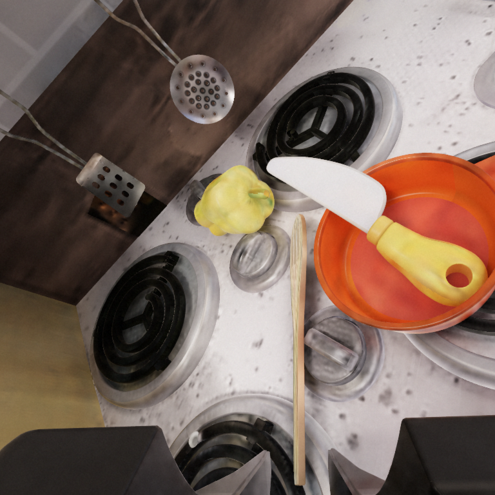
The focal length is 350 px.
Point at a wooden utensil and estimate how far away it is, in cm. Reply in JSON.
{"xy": [298, 427], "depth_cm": 17.5}
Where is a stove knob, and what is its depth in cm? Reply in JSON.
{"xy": [327, 357], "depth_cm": 18.6}
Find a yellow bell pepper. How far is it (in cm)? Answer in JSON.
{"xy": [231, 193], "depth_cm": 23.9}
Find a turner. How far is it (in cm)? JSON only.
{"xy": [98, 160], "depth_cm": 25.5}
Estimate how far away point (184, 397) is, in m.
0.246
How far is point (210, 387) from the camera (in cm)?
23.9
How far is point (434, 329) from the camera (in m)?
0.157
